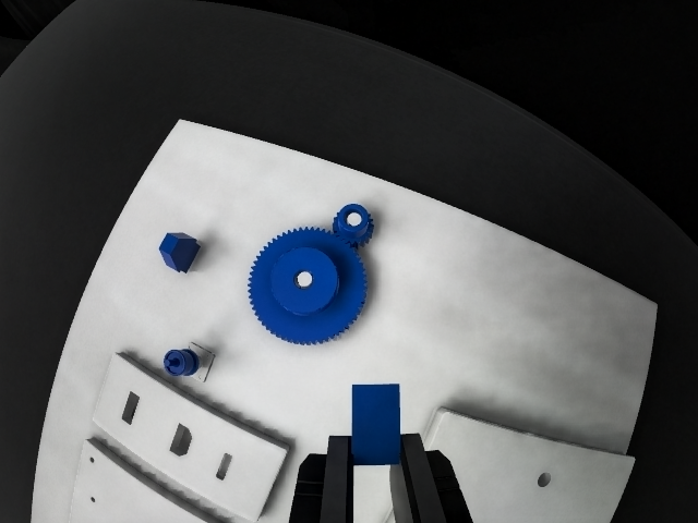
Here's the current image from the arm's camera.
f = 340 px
depth from camera for the small blue block at (181, 246)

The small blue block at (181, 246) sits about 16.6 cm away.

Can you tell how far the large blue disc at (292, 255) is from the camera?

Its depth is about 16.5 cm.

Does the gap between the lens and the small blue cylinder at (184, 359) exceed 9 cm? Write 1 for yes and 0 for no.

1

Between the small blue block at (181, 246) and the small blue cylinder at (184, 359), how far is it?

~6.0 cm

